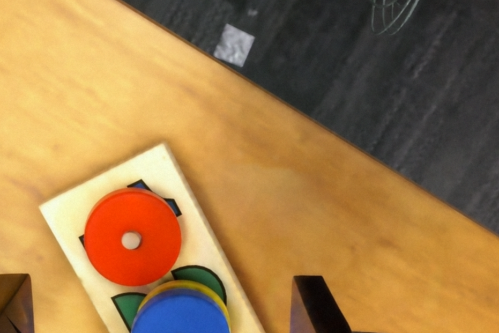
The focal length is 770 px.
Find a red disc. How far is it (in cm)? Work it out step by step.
Location: (142, 206)
Edge pixels: (132, 187), (132, 286)
Apparent size = 286 − 187 = 99 px
Physical size ≈ 3.7 cm
Distance = focal length × physical size / apparent size = 770 × 3.7 / 99 = 28.8 cm
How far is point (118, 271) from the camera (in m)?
0.287
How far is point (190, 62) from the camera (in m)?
0.291
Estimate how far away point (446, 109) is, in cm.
116.5
